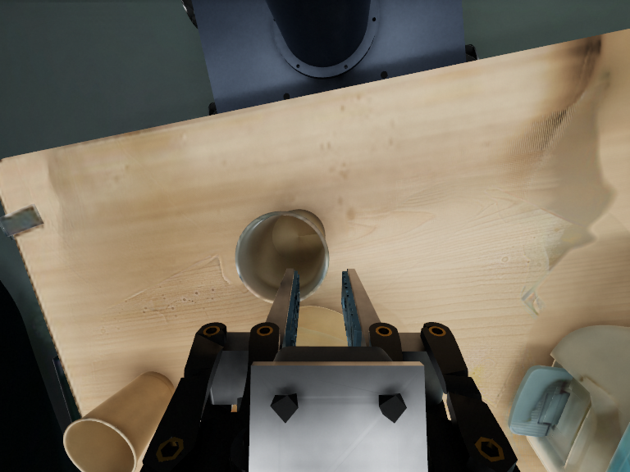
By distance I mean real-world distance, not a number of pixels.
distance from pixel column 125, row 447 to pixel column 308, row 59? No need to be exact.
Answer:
60cm
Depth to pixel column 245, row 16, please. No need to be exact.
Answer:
56cm
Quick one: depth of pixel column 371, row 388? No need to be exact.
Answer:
5cm
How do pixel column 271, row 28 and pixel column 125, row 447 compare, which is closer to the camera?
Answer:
pixel column 125, row 447
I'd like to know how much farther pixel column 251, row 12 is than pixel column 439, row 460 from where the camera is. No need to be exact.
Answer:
49cm
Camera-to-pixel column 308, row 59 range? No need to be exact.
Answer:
53cm
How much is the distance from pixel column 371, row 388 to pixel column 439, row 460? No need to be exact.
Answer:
5cm
